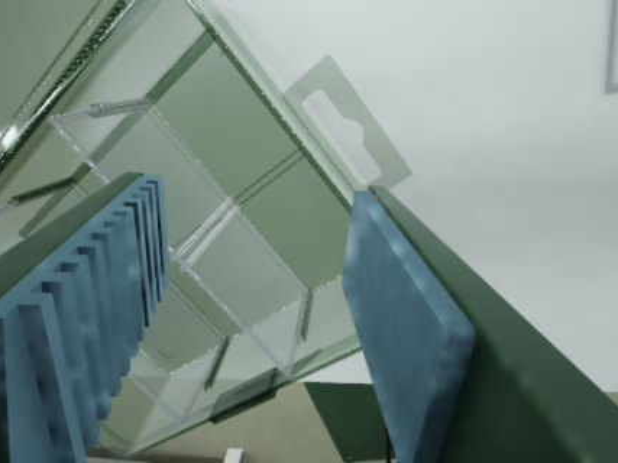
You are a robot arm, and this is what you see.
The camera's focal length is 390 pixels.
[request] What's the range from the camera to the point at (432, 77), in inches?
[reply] I'd estimate 5.3 inches.
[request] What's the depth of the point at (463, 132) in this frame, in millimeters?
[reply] 140 millimeters from the camera.
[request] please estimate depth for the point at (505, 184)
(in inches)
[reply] About 5.8 inches from the camera.
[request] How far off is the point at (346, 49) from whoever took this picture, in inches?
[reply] About 5.3 inches.
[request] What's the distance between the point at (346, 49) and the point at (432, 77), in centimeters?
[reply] That's roughly 3.1 centimeters.
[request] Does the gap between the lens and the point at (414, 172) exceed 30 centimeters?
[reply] No
